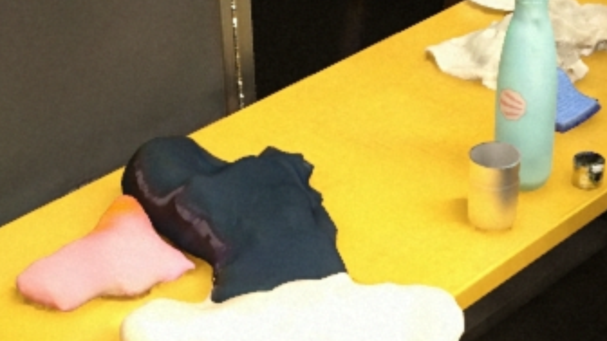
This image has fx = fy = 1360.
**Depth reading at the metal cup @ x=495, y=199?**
approx. 147 centimetres

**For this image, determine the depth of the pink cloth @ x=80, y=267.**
approx. 141 centimetres

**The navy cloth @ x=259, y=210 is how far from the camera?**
approx. 143 centimetres

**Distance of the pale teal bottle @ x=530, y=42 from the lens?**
approx. 146 centimetres

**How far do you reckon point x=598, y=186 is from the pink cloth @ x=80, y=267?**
approx. 60 centimetres

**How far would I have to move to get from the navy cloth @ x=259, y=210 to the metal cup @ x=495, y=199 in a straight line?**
approx. 26 centimetres

